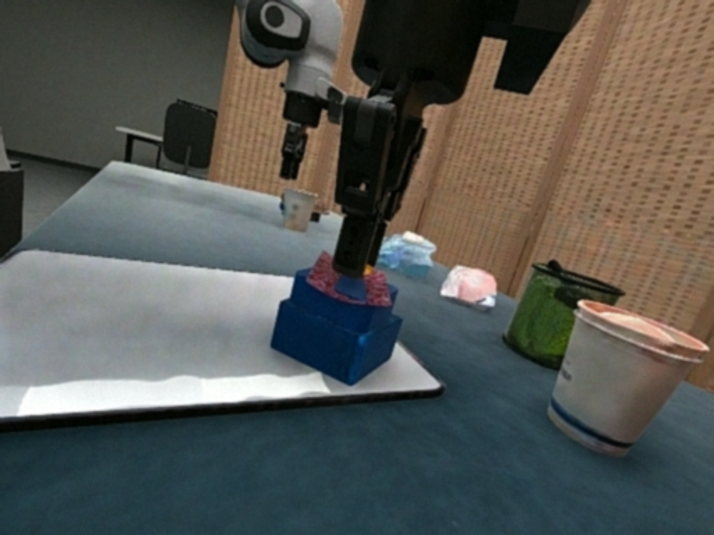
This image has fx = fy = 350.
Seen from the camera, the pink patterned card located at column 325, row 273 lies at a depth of 0.247 m.
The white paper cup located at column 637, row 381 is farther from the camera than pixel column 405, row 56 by 0.035 m.
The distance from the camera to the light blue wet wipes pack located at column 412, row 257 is 0.603 m.
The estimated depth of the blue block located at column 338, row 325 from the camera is 0.228 m.
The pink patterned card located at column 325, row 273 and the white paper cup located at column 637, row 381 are 0.215 m apart.
